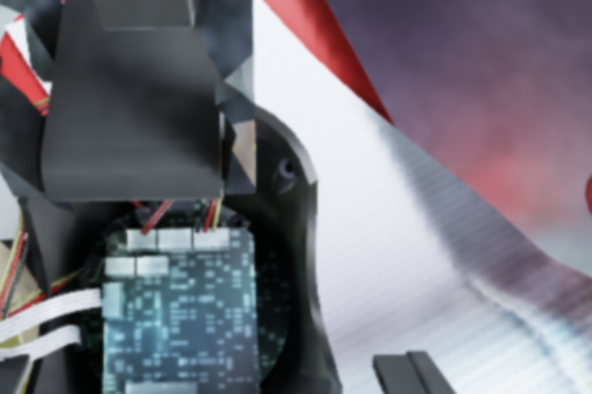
What's the horizontal offset of the spot at pixel column 346, row 179 from the tool tip in this view?
11.3 cm to the right
how much left or right till im lined up with the spot at pixel column 360, row 171
12.5 cm to the right
Tell me how much farther the gripper must advance to line up with the spot at pixel column 346, row 179.
36.2 cm
